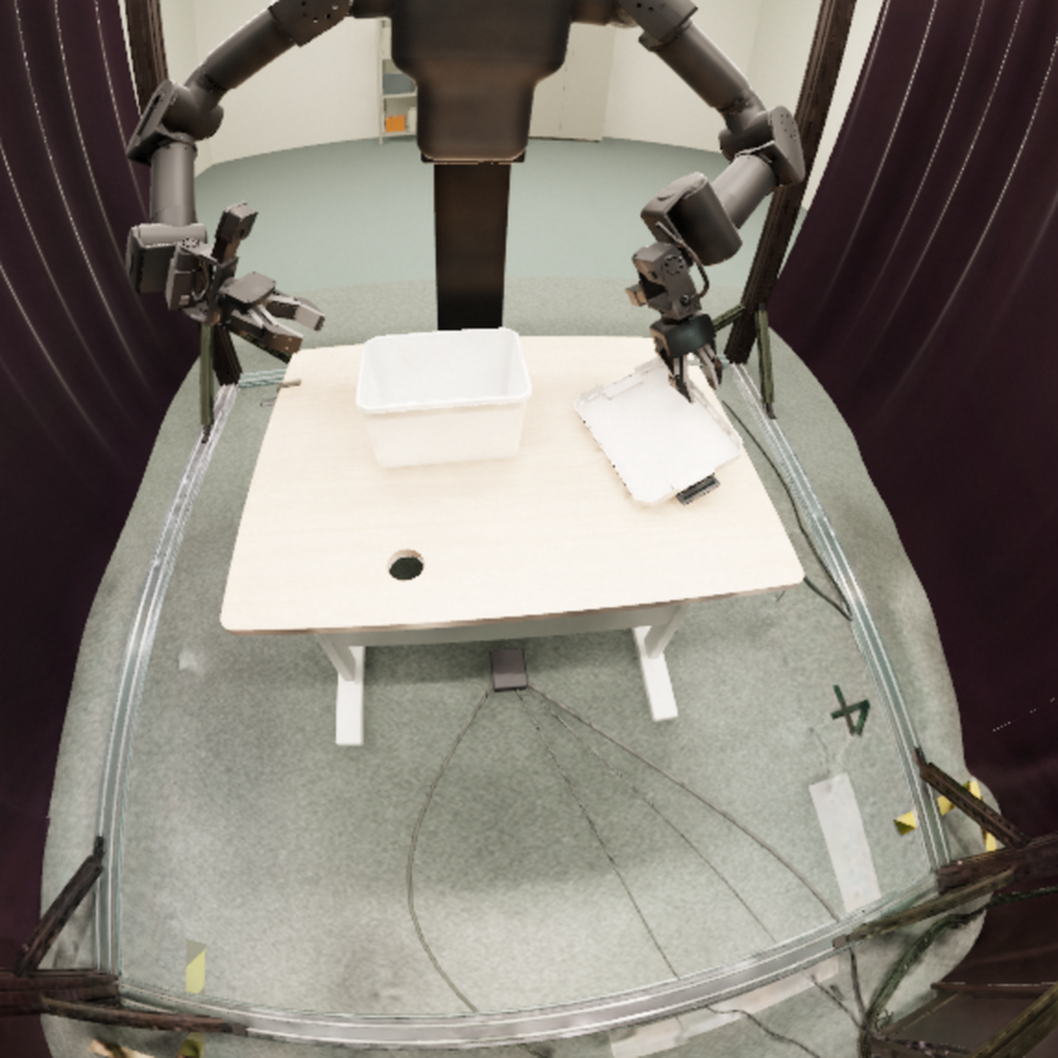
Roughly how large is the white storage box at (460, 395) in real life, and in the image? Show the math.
Actual size: about 23.8 cm
Edge pixels: (356, 403), (531, 390)
Size in pixels = sqrt((531 - 356)^2 + (403 - 390)^2) = 175 px
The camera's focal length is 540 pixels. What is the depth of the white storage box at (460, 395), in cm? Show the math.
Distance = focal length * actual size / size in pixels = 540 * 23.8 / 175 = 73.4 cm
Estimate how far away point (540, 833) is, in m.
1.001
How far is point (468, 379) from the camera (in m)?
0.847
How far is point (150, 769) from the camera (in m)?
0.949
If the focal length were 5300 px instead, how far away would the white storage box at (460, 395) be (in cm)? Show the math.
Distance = focal length * actual size / size in pixels = 5300 * 23.8 / 175 = 720.8 cm
